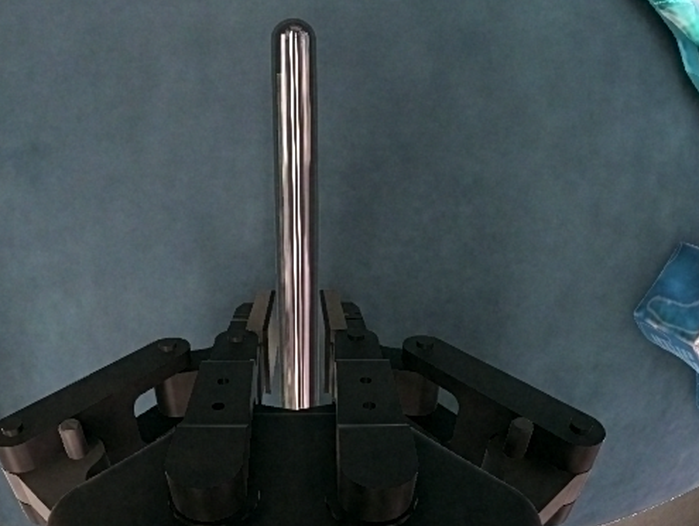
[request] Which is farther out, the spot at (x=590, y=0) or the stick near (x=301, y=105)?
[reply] The spot at (x=590, y=0).
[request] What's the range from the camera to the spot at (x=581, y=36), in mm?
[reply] That's 156 mm.
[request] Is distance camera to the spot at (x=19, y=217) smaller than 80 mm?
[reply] No
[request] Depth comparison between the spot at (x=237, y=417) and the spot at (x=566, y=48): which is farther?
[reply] My answer is the spot at (x=566, y=48).
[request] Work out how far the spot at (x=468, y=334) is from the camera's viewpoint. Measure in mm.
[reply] The camera is 193 mm from the spot at (x=468, y=334).
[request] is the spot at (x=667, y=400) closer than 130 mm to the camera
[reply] No
